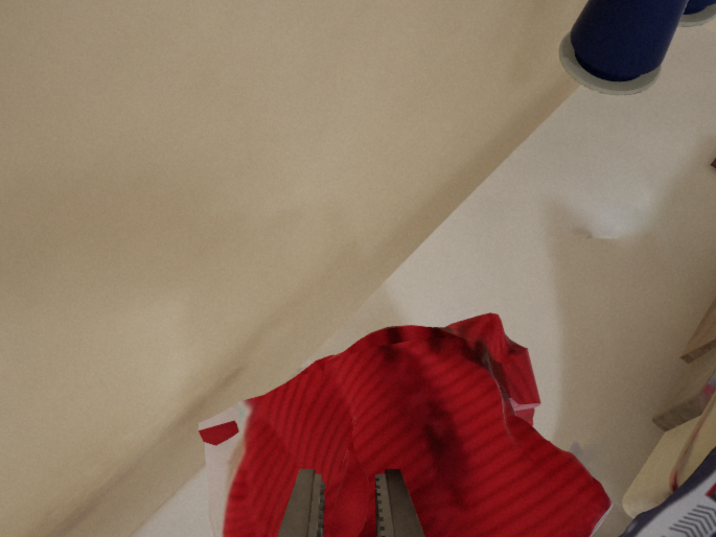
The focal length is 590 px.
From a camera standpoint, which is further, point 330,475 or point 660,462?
point 660,462

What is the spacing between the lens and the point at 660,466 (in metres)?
0.442

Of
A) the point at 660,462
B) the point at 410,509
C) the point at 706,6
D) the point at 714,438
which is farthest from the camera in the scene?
the point at 706,6

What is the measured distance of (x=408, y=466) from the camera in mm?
185

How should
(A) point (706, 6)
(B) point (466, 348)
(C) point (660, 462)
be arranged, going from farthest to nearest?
(A) point (706, 6), (C) point (660, 462), (B) point (466, 348)

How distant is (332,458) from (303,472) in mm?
23

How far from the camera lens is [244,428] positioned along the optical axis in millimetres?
243

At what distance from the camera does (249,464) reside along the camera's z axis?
239 millimetres

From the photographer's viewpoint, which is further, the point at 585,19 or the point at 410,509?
the point at 585,19

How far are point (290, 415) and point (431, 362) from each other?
61mm

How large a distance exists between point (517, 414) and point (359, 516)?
0.443 ft

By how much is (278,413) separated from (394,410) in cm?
6.0

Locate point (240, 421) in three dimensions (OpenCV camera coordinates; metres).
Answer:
(-0.048, 0.063, 0.244)

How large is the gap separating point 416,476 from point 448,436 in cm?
1.8

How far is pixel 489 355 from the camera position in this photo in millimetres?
218

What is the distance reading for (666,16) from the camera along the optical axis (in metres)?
0.423

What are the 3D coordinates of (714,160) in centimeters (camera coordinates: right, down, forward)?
(37.2, -11.3, 62.3)

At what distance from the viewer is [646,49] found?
44.4 cm

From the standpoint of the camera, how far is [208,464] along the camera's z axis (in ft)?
0.842

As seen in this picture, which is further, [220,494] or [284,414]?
[220,494]

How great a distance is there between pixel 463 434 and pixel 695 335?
42.2 cm

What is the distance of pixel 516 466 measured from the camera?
18.9 centimetres

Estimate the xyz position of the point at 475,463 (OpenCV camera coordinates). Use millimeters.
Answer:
(37, 62, 191)
